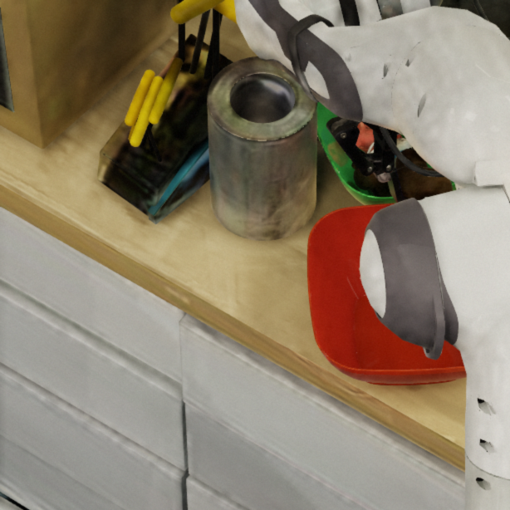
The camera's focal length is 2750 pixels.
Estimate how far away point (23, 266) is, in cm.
285.8
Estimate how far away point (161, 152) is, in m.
2.713
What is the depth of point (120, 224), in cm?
271.9
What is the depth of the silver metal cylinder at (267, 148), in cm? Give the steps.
Real size ≈ 10.4 cm
Opposite edges: (208, 148), (317, 148)
Apparent size = 317 - 208 = 109 px
Distance from the camera = focal length * real size / apparent size = 2750 * 10.4 / 109 = 262.4 cm
